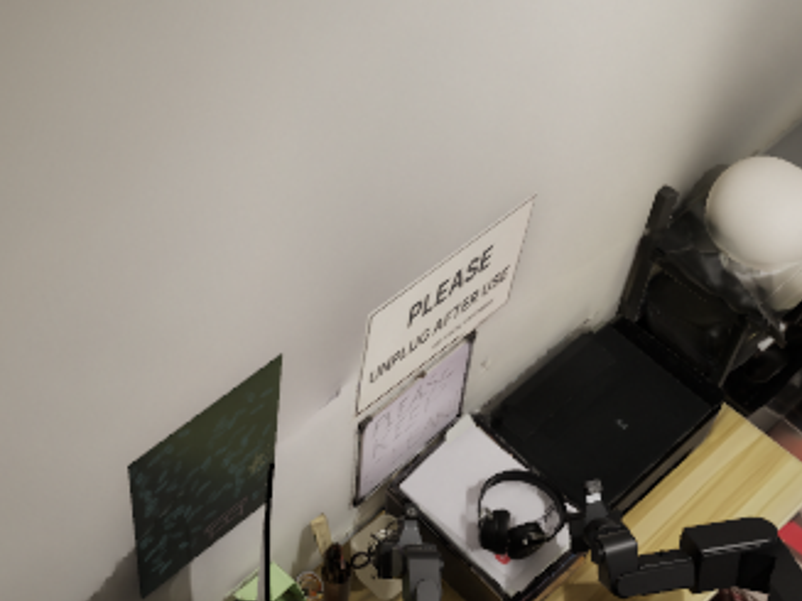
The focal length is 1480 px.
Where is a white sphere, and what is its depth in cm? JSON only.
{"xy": [793, 212], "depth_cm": 299.0}
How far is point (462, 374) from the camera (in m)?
2.90
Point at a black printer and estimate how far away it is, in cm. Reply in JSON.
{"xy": [638, 398], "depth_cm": 307.9}
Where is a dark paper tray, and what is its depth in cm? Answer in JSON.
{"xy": [481, 582], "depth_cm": 284.4}
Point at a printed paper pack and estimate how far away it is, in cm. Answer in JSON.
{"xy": [440, 486], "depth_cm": 292.2}
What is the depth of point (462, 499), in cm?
291.4
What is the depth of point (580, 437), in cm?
302.0
